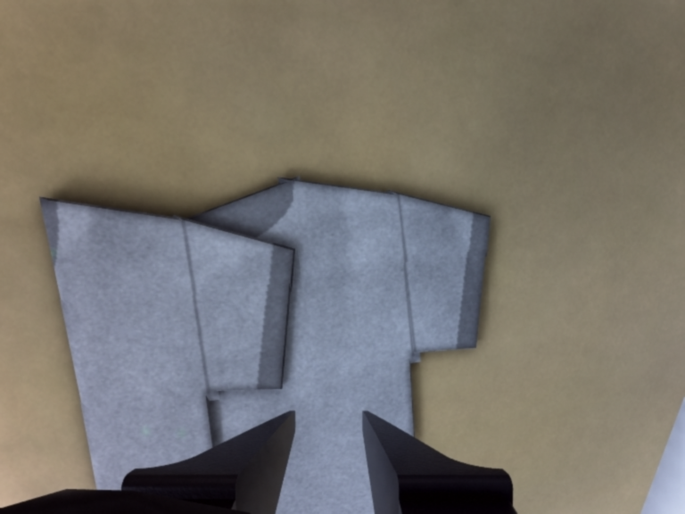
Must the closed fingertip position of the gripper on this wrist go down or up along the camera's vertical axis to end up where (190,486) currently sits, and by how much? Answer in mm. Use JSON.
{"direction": "up", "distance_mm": 20}

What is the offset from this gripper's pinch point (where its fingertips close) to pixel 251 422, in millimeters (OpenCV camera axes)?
(-56, 33, 65)

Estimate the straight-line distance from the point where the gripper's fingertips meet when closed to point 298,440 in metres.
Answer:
0.090

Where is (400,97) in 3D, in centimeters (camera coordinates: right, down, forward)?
(3.8, -10.4, 22.1)

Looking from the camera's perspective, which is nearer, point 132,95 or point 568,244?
point 132,95

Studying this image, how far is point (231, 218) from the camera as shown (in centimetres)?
21.2

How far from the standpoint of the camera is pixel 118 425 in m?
0.215

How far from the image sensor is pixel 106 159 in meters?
0.203

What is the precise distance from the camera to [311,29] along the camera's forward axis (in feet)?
0.686

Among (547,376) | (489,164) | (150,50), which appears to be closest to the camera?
(150,50)

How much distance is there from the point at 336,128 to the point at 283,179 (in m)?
0.048

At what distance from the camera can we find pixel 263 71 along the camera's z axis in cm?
20.8

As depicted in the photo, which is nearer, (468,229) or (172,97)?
(172,97)

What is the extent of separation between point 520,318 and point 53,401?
32.4 centimetres

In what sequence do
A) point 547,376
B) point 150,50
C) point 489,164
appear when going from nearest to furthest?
1. point 150,50
2. point 489,164
3. point 547,376

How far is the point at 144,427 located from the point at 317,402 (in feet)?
0.369

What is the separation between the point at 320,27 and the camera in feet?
0.687

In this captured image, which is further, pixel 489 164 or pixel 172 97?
pixel 489 164

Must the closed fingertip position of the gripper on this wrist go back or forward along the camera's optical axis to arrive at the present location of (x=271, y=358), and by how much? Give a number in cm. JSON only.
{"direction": "forward", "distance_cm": 5.7}

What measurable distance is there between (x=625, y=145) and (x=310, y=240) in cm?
23.9

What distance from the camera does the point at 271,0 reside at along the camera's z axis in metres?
0.204

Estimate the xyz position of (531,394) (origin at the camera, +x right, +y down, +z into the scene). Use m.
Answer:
(0.147, 0.107, 0.263)

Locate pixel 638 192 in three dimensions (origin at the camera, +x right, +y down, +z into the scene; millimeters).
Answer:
(221, -48, 253)

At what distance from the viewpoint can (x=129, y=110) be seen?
0.661 feet

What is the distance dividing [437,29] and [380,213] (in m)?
0.124

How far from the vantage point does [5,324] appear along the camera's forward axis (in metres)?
0.208

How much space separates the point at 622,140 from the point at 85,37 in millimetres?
357
